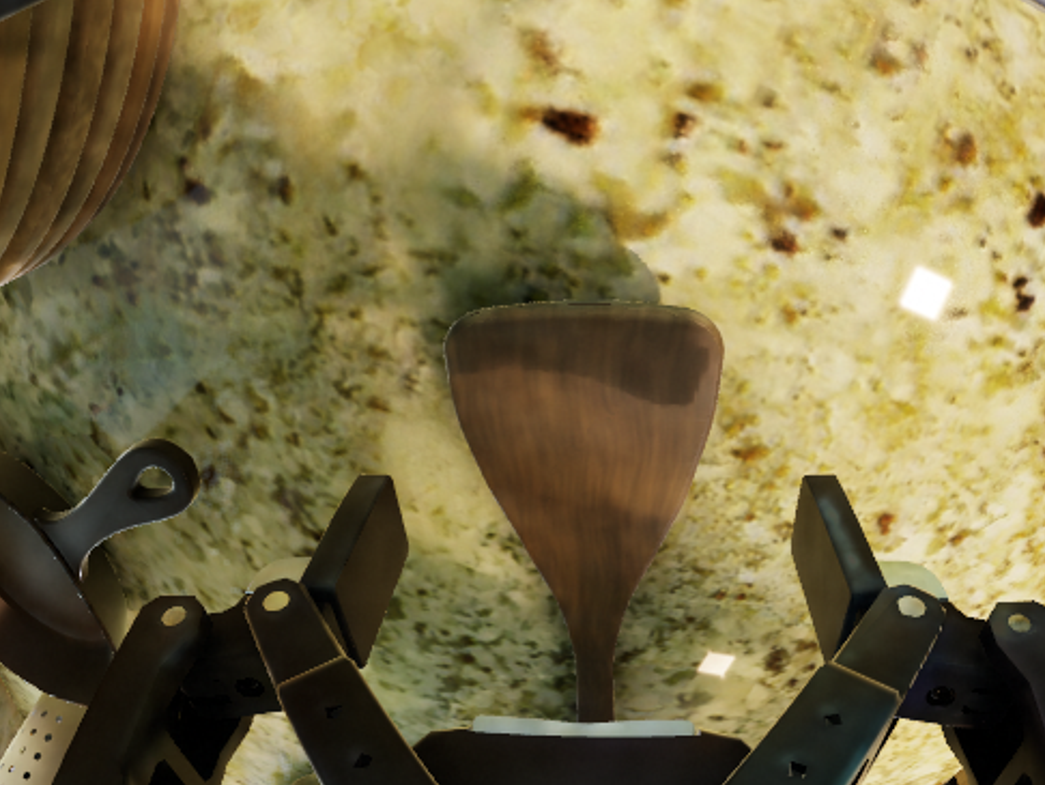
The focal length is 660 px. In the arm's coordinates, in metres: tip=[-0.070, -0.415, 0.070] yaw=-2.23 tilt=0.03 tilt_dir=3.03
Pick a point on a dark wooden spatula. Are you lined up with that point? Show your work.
Dark wooden spatula: pixel (603, 379)
Spot straight below the gripper: (598, 411)
Error right in the picture ≈ 0.001 m
Error up in the picture ≈ 0.011 m
Picture right, in the arm's axes = (cos(yaw), sin(yaw)) = (cos(-2.23), sin(-2.23)) = (-0.612, -0.790)
Picture up, in the arm's axes = (-sin(yaw), cos(yaw)) = (0.790, -0.612)
Move = error right · picture right + error up · picture up = 0.001 · (-0.612, -0.790) + 0.011 · (0.790, -0.612) = (0.008, -0.008) m
Goal = tip + move = (-0.070, -0.415) + (0.008, -0.008) = (-0.062, -0.423) m
Distance to move = √(0.008² + (-0.008)²) = 0.011 m
Lined up (within 0.02 m)? 0.011 < 0.02, so yes
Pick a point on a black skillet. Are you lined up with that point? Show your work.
Black skillet: pixel (22, 577)
Spot straight below the gripper: (598, 411)
Error right in the picture ≈ -0.307 m
Error up in the picture ≈ -0.106 m
Picture right, in the arm's axes = (cos(yaw), sin(yaw)) = (cos(-2.23), sin(-2.23)) = (-0.612, -0.790)
Picture up, in the arm's axes = (-sin(yaw), cos(yaw)) = (0.790, -0.612)
Move = error right · picture right + error up · picture up = -0.307 · (-0.612, -0.790) + (-0.106) · (0.790, -0.612) = (0.104, 0.307) m
Goal = tip + move = (-0.070, -0.415) + (0.104, 0.307) = (0.034, -0.108) m
Distance to move = √(0.104² + 0.307²) = 0.324 m
Lined up (within 0.02 m)? 0.324 ≥ 0.02, so no
